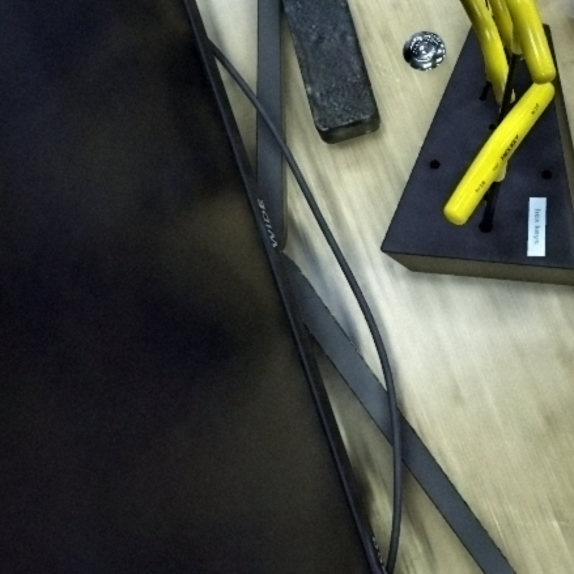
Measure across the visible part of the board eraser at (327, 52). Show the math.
Real size ≈ 4.5 cm
Endpoints: (298, 61), (359, 44)
Size in the image = √((359 - 298)² + (61 - 44)²) = 63 px
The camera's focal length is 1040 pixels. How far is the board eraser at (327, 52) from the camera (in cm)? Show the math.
Distance = focal length · real size / size in the image = 1040 · 4.5 / 63 = 74.3 cm
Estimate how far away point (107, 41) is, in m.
0.55
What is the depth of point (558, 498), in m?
0.67
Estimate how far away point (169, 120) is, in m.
0.58
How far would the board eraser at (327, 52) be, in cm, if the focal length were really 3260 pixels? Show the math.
Distance = focal length · real size / size in the image = 3260 · 4.5 / 63 = 232.9 cm
